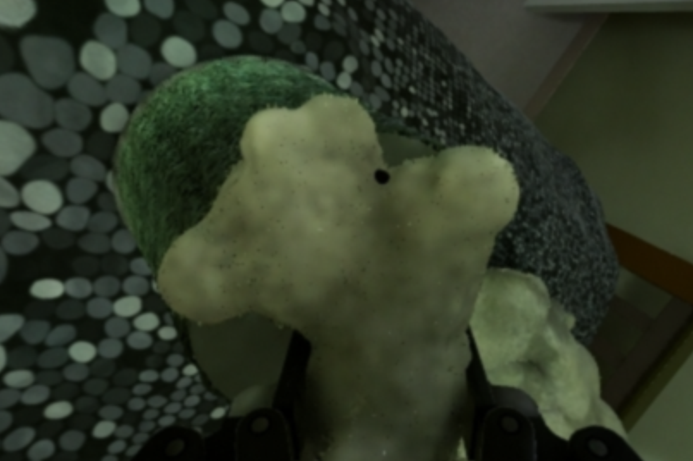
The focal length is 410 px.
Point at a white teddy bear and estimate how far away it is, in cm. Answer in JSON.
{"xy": [367, 325], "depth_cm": 10.8}
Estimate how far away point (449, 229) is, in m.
0.10
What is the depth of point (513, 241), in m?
0.70
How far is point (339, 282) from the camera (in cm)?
10.1
